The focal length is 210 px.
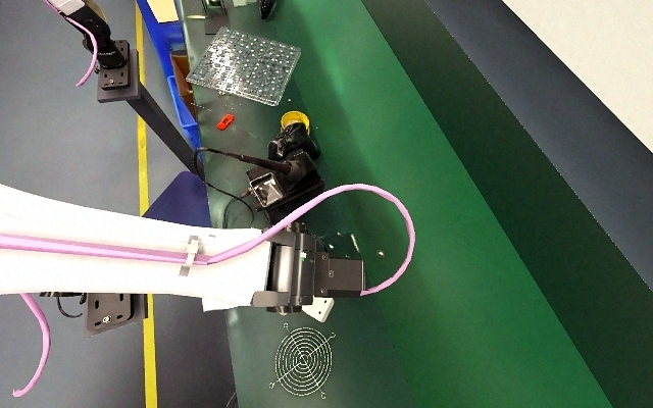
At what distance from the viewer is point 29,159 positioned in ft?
4.10

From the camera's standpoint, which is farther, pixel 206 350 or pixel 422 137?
pixel 206 350

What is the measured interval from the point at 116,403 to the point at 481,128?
6.057 feet

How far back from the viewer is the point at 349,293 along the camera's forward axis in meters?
0.28

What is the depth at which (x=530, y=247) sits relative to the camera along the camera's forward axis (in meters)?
0.60

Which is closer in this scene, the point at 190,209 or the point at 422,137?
the point at 422,137

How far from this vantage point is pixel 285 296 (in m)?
0.18

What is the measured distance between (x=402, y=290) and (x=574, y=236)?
584 mm

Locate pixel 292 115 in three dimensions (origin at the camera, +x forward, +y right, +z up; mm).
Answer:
(636, -102, 264)

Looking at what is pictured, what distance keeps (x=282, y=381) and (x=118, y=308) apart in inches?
13.59

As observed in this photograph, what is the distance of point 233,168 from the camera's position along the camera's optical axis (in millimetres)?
580

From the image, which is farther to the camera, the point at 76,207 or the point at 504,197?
the point at 504,197

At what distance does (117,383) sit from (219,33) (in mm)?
1511

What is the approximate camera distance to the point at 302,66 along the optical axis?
2.513ft

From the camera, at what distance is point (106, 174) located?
4.179 feet

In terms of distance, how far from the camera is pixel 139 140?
1.38 metres

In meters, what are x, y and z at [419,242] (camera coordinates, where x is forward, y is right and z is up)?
(0.568, 0.250, -0.102)
